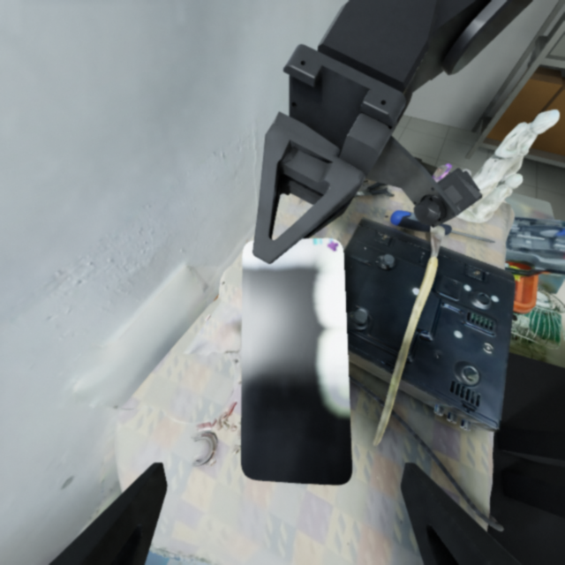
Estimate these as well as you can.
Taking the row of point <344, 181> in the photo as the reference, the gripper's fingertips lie below it.
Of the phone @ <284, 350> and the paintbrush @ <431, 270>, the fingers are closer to the phone.
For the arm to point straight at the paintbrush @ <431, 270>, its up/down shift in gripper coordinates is 2.3 centimeters up.
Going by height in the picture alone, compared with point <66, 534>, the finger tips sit higher.
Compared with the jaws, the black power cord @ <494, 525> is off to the right.
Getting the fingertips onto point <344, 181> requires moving 3.7 centimeters to the right, 11.1 centimeters up and 8.7 centimeters forward.
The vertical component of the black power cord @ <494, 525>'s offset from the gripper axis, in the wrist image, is 16.7 centimeters down.
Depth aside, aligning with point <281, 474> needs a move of 0.1 centimeters to the left and 6.6 centimeters down.
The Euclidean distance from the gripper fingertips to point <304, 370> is 6.7 centimeters.
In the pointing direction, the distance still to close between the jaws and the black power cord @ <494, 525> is 6.8 centimeters.
